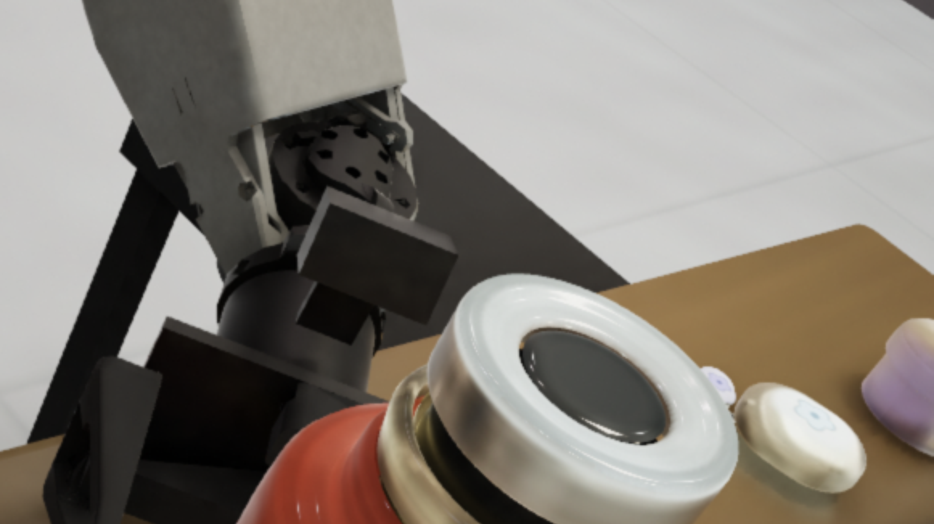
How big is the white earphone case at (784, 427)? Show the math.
Actual size ≈ 6.5 cm
Edge pixels: (741, 398), (859, 477)
Apparent size = √((859 − 741)² + (477 − 398)²) = 142 px
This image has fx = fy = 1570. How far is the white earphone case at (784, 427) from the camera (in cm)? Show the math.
Distance from the camera = focal length × actual size / apparent size = 1570 × 6.5 / 142 = 71.9 cm
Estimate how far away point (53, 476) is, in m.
0.51
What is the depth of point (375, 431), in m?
0.27
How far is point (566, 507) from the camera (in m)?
0.24
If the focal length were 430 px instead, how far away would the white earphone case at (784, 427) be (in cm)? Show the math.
Distance from the camera = focal length × actual size / apparent size = 430 × 6.5 / 142 = 19.7 cm
